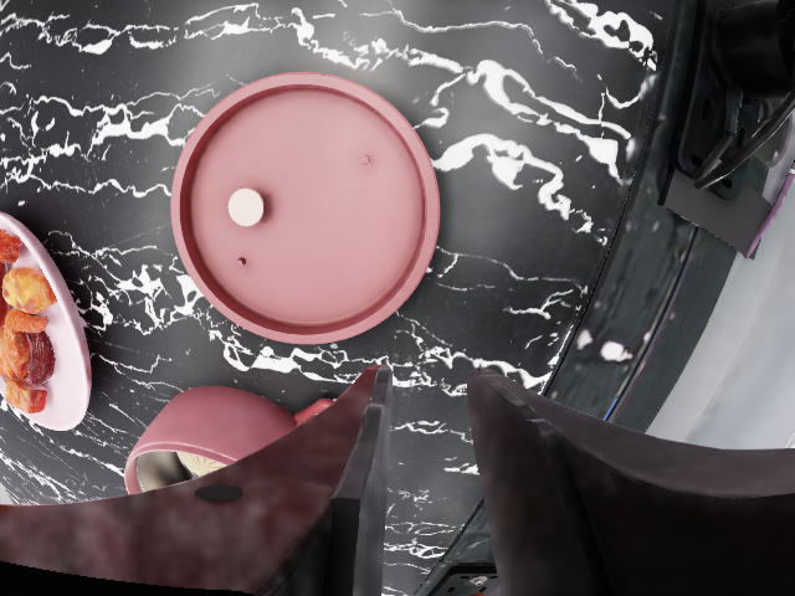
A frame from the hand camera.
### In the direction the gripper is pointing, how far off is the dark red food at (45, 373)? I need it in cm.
about 5.2 cm

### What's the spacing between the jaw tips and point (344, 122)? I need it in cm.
about 13.5 cm

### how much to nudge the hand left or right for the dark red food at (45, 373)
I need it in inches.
left 11.7 in

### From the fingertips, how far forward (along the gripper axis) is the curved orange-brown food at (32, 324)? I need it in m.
about 0.065 m

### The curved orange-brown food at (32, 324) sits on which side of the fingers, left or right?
left

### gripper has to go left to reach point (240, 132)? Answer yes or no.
yes

